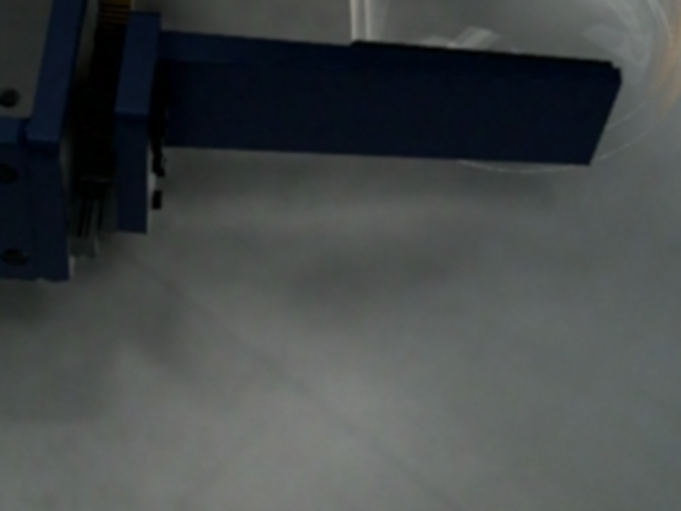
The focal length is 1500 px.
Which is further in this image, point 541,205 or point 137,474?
point 541,205

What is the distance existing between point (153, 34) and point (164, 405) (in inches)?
2.89

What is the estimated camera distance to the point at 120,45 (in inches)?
11.46

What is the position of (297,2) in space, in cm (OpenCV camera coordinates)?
(-1.0, -6.0, 35.5)

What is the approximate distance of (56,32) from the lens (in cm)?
26.7

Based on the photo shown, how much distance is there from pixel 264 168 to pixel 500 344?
0.066 m

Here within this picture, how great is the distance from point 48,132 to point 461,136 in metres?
0.086

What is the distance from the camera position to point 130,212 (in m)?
0.286

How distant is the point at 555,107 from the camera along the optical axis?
0.292m

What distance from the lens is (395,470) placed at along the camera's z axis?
0.286 m

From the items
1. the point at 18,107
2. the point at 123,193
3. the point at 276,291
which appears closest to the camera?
the point at 18,107

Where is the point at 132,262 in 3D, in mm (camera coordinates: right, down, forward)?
(-44, 2, 315)

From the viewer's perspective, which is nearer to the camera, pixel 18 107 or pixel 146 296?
pixel 18 107

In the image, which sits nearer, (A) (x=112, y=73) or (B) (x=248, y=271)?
(A) (x=112, y=73)

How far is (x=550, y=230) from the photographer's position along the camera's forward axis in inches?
12.42

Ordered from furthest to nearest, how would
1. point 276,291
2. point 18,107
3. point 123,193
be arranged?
point 276,291
point 123,193
point 18,107

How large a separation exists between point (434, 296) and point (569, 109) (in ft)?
0.154

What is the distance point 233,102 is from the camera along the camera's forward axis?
0.288 m

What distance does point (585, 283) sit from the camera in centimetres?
30.8

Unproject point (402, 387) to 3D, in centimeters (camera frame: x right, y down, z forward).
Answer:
(1.2, 2.6, 29.6)

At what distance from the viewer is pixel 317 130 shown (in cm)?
29.6

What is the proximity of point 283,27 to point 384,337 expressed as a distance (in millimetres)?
88

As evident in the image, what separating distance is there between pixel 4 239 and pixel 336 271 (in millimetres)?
71
